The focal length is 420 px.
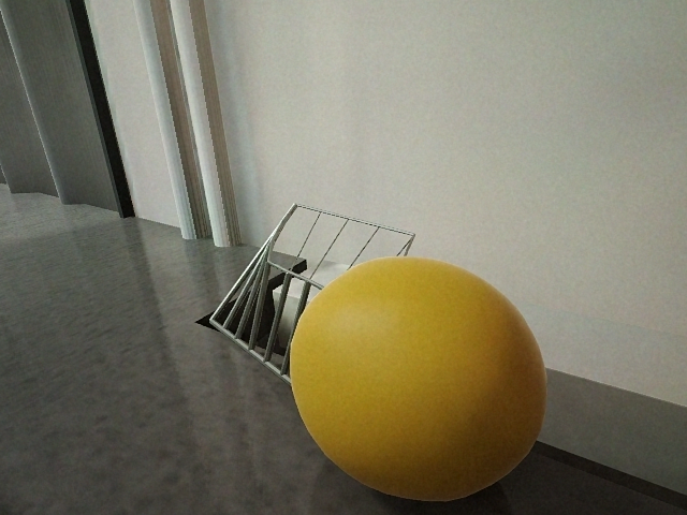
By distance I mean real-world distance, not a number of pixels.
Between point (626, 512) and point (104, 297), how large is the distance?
298mm

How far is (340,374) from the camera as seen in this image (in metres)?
0.111

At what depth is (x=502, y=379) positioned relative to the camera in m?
0.103

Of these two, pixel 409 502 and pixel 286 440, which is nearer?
pixel 409 502

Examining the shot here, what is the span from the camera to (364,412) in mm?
106

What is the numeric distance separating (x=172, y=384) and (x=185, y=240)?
8.44 inches

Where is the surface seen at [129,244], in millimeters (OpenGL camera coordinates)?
(-196, 12, -385)

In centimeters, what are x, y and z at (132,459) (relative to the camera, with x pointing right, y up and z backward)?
(-7.9, -7.6, -15.7)

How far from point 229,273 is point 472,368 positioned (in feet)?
0.793

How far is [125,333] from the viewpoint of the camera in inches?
9.49

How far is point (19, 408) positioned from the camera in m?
0.186

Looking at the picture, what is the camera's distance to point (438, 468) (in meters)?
0.104

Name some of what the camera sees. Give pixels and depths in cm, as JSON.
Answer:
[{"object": "yellow melon", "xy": [412, 402], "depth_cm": 10.1}]

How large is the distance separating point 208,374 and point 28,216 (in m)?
0.439

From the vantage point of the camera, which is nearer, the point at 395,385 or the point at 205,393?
the point at 395,385

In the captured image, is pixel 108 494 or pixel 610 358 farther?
pixel 610 358

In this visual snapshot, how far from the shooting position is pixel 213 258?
343 mm

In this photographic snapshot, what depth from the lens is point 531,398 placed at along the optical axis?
0.355 ft
